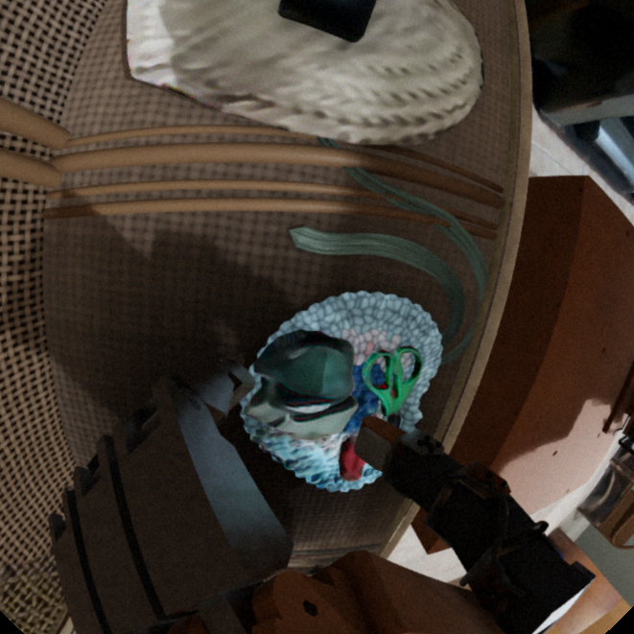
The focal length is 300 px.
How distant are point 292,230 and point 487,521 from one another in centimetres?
21.1

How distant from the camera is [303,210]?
20.6 centimetres

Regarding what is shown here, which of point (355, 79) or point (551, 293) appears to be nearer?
point (355, 79)

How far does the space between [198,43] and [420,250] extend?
233 millimetres

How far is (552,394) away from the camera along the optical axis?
298 millimetres

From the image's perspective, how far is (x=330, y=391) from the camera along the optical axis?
0.766ft

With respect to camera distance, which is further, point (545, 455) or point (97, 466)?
point (545, 455)

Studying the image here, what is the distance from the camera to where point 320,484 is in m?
0.29

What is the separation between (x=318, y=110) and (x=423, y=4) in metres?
0.17

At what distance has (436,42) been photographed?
0.17m

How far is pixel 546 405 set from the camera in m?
0.30

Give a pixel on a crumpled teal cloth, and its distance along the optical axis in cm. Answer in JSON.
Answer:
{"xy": [311, 361], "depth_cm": 22.1}

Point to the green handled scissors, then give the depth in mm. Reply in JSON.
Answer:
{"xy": [383, 389], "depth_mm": 253}

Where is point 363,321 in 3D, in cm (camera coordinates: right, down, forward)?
(3.6, 0.4, 23.5)

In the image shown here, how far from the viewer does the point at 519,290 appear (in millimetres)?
316

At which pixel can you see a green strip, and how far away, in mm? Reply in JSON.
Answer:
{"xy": [480, 275], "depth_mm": 253}

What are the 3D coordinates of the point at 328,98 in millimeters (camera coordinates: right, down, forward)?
(8, -150, 171)

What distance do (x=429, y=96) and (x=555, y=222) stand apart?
0.21 meters

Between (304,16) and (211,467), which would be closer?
(211,467)

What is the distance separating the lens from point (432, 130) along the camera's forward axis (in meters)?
0.19
